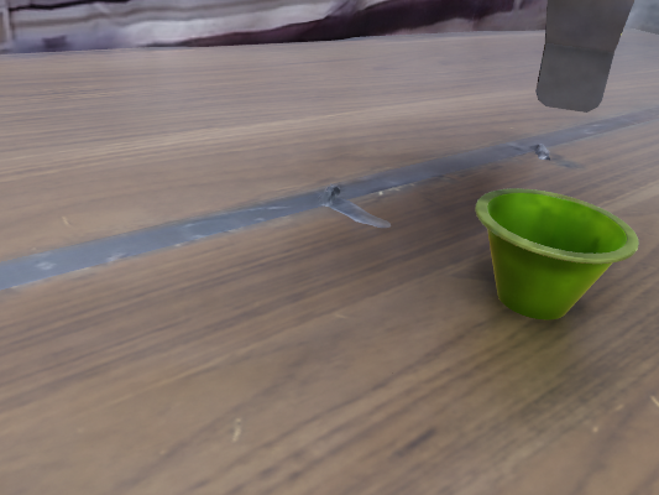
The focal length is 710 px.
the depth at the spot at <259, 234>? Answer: Approximately 29.0 centimeters.
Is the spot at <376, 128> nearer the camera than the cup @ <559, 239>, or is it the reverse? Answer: The cup @ <559, 239>.
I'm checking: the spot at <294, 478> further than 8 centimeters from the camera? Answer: Yes.
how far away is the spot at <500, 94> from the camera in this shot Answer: Approximately 55.5 centimeters.
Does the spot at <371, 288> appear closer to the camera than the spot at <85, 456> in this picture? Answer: No.
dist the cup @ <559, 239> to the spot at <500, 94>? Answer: Approximately 30.7 centimeters.
